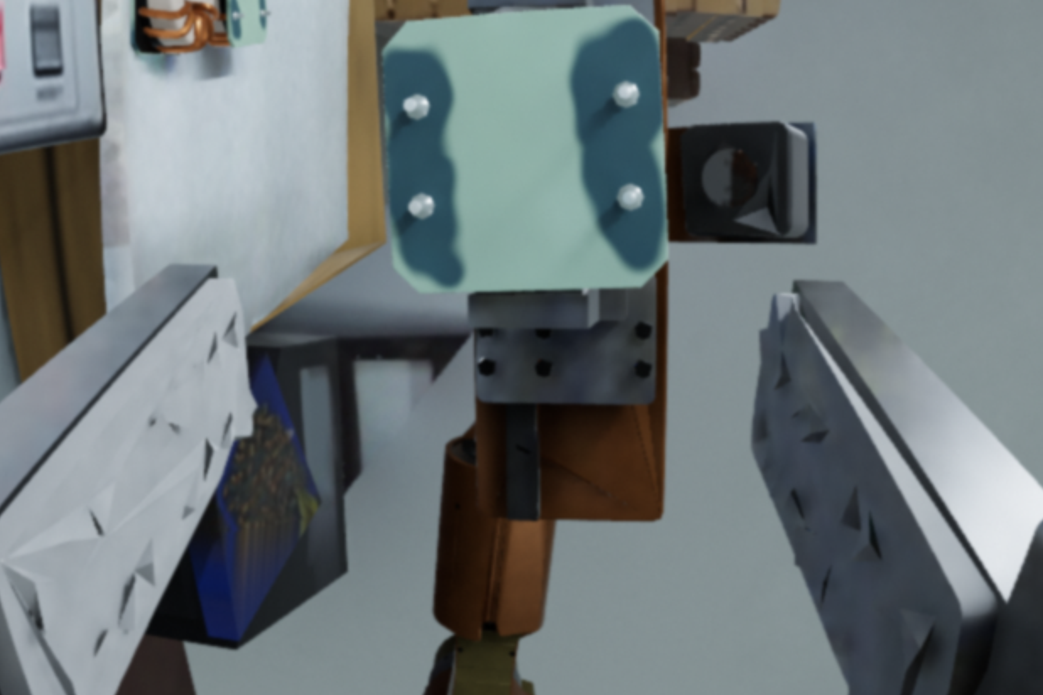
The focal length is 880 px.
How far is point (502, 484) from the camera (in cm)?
20.0
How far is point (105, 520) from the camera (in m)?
0.044
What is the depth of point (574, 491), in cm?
20.0
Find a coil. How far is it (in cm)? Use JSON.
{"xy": [525, 100], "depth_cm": 10.9}
